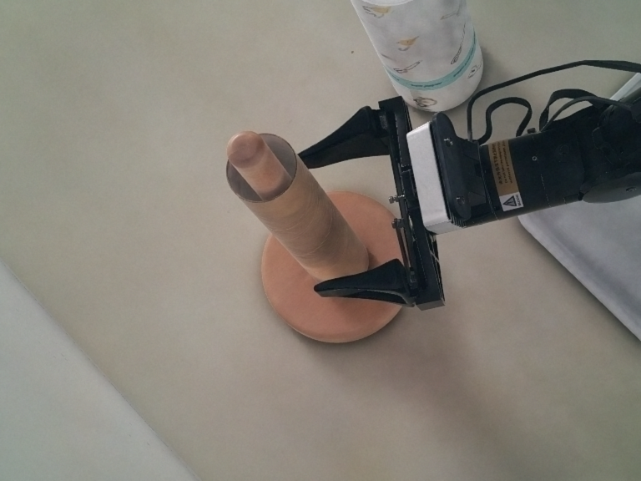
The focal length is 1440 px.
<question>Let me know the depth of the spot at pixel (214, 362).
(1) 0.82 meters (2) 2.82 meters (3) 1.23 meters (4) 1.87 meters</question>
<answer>(3)</answer>
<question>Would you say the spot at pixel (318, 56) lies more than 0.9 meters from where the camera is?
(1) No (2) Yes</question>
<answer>(2)</answer>
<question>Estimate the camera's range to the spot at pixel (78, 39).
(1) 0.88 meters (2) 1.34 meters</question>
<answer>(2)</answer>
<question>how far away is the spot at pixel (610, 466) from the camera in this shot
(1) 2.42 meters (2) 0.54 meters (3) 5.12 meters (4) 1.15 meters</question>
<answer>(4)</answer>
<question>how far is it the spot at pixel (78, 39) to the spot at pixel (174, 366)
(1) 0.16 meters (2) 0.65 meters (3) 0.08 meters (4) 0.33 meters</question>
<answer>(4)</answer>
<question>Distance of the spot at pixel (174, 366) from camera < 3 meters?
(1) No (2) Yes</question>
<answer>(2)</answer>
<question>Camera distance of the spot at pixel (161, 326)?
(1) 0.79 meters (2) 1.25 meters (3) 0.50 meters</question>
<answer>(2)</answer>
